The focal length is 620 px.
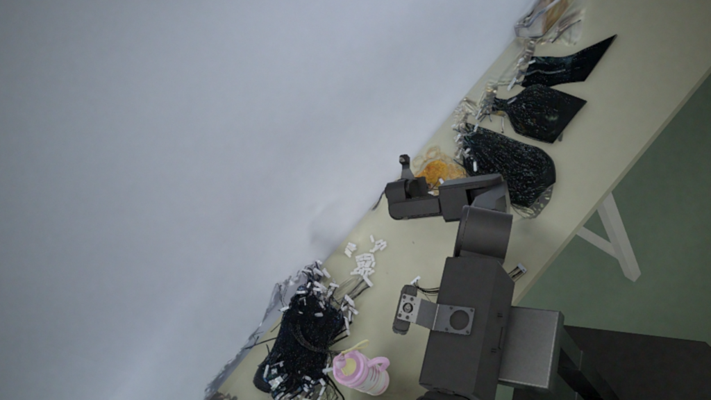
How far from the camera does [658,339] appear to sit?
1917mm

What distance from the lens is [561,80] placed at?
1918mm

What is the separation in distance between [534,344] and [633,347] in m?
0.91

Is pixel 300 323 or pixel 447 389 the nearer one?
pixel 447 389

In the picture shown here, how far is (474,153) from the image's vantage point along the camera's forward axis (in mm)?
1930

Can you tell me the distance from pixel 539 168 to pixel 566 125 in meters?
0.17

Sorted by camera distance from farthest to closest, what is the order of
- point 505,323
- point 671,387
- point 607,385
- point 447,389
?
point 671,387 > point 607,385 > point 505,323 > point 447,389

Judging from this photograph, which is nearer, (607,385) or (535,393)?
(535,393)

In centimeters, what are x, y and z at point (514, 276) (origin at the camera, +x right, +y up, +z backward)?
(43.1, -20.8, -169.5)

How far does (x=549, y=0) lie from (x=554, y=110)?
44.8cm

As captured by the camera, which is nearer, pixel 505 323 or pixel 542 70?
pixel 505 323

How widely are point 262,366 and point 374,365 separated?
39.8 centimetres

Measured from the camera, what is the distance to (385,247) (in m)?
1.96

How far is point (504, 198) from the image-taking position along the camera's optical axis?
1474 mm

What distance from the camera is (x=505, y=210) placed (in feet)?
4.65

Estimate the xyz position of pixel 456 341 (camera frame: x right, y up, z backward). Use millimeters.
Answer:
(190, -265, -1172)

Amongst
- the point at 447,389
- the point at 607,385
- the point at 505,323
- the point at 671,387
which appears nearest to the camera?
the point at 447,389

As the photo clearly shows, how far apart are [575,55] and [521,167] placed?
420 mm

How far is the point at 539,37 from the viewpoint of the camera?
2040mm

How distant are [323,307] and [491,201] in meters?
0.70

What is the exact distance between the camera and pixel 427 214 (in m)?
1.71

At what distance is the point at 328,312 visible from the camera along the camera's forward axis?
1.91 metres

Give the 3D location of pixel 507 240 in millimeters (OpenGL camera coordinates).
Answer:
(304, -81, -1246)
